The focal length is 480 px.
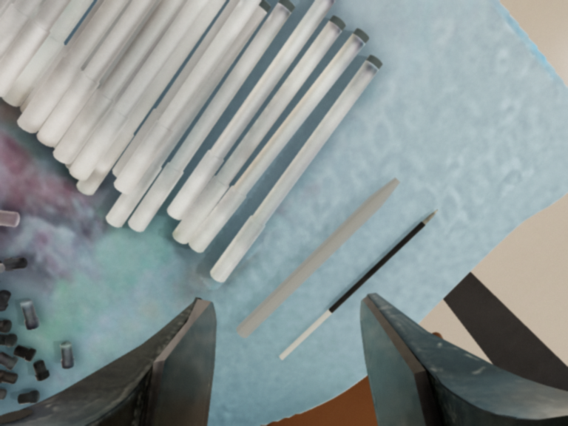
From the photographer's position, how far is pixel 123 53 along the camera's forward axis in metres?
0.24

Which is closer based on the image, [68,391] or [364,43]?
[68,391]

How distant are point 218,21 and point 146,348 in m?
0.19

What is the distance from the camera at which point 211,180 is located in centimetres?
26.2

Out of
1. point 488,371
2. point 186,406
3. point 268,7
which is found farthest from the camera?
point 268,7

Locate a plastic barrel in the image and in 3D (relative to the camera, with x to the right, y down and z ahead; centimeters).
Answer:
(330, 242), at (2.6, 1.6, 27.1)

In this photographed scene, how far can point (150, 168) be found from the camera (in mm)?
258

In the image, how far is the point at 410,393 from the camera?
0.09 meters

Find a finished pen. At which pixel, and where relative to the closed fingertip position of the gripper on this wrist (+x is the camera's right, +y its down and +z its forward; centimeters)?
(235, 252), offset (-2.7, -0.1, 13.0)

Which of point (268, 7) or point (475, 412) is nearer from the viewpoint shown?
point (475, 412)

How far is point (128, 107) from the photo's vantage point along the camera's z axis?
0.24 metres

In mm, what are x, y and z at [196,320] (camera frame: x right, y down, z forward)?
(-21, 26, 117)

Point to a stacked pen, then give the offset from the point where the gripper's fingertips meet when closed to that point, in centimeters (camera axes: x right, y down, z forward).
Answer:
[32,31], offset (-12.1, -11.1, 9.3)

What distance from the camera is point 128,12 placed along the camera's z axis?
233 millimetres

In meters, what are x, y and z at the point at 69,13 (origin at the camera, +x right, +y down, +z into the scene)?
(-0.106, -0.099, 0.239)

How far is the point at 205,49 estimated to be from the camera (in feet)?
0.80

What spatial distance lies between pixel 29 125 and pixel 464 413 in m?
0.24

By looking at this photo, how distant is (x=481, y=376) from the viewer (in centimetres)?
7.9

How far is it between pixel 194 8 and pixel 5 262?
0.576 ft

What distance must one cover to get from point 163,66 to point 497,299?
377 mm
